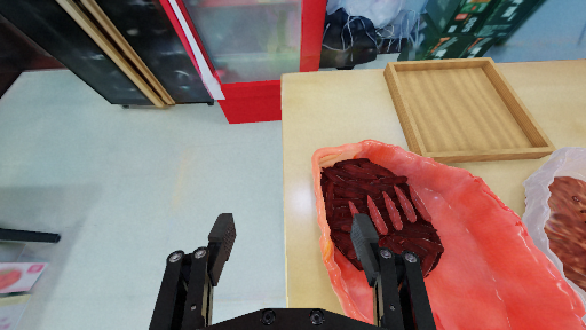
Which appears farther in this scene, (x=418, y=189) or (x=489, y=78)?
(x=489, y=78)

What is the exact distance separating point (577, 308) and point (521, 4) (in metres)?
1.52

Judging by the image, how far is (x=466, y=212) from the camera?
0.851 ft

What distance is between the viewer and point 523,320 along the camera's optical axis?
0.679ft

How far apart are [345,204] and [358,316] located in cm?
12.0

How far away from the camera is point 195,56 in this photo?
82.0 cm

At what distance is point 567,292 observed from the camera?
0.613 ft

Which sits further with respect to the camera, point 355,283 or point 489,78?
point 489,78

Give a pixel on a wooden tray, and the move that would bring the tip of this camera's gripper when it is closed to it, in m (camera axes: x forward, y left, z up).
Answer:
(468, 64), offset (0.265, -0.346, 0.234)

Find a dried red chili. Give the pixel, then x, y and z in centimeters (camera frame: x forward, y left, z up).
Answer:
(409, 210), at (24.5, -14.8, -5.8)

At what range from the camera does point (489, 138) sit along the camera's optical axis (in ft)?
1.04

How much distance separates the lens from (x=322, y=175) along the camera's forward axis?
0.29 m

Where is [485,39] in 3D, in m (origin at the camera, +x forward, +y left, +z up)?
(1.160, -1.160, 0.754)

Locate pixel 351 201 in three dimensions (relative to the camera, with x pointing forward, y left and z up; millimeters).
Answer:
(261, -80, -49)

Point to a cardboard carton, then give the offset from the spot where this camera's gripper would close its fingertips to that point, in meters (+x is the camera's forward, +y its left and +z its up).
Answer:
[503, 21], offset (0.928, -1.136, 0.814)

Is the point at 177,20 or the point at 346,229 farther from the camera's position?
the point at 177,20

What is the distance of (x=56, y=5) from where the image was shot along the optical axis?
774 mm

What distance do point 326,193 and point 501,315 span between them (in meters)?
0.24

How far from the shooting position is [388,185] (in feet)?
0.90

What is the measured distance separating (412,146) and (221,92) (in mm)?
958
